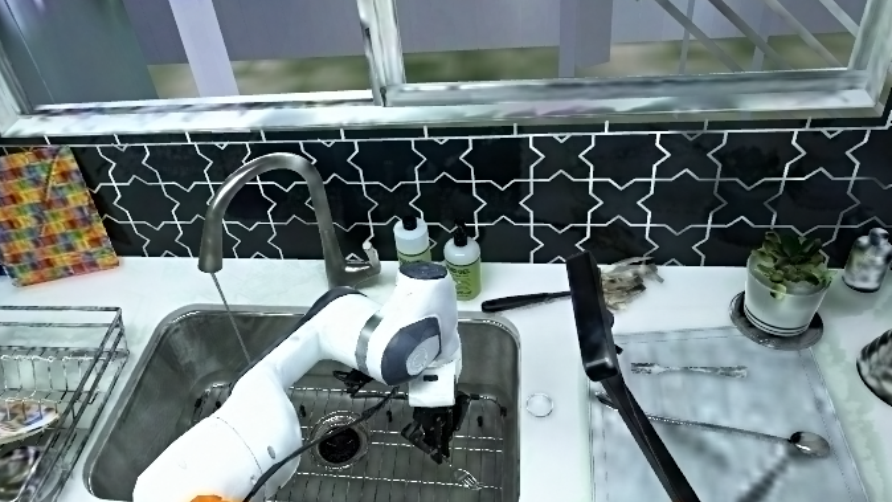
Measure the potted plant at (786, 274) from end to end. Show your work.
Actual size ~ 17.3 cm
Endpoints: (759, 328), (806, 238)
Apparent size = sqrt((806 - 759)**2 + (328 - 238)**2) = 102 px
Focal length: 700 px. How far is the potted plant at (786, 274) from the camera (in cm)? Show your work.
Distance from the camera = focal length * actual size / apparent size = 700 * 17.3 / 102 = 118.7 cm
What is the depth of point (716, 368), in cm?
114.6
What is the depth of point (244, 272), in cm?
150.8
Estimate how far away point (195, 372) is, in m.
1.531
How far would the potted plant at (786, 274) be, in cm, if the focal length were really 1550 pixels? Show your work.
Distance from the camera = focal length * actual size / apparent size = 1550 * 17.3 / 102 = 262.9 cm
